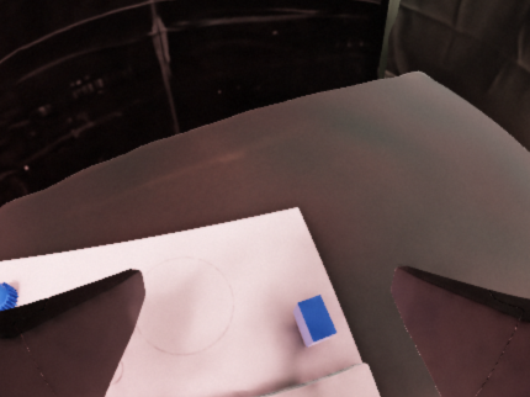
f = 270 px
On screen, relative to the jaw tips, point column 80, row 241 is higher.
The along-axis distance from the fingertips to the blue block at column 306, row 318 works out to 2.3 centimeters.
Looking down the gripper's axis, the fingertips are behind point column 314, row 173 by 14.3 centimeters.
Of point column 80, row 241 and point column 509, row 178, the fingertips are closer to point column 80, row 241.
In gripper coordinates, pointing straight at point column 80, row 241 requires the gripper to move down.
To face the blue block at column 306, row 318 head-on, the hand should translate 1.8 centimeters to the right and 3.2 centimeters down.
